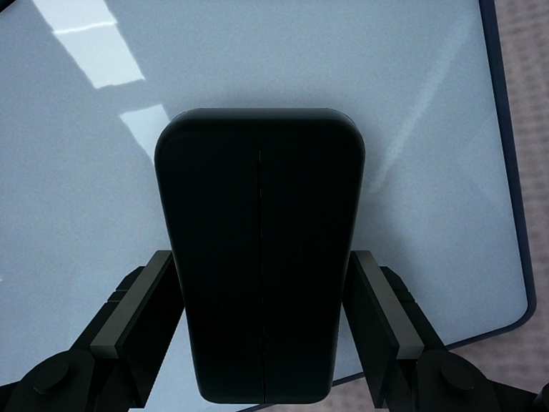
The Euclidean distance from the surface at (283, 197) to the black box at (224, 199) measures fourteen millimetres.
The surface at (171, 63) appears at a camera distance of eighty-nine millimetres.
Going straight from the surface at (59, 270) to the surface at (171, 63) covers one hundred nine millimetres.
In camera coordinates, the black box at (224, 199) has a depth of sixty-five millimetres.
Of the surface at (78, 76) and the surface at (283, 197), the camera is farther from the surface at (78, 76).
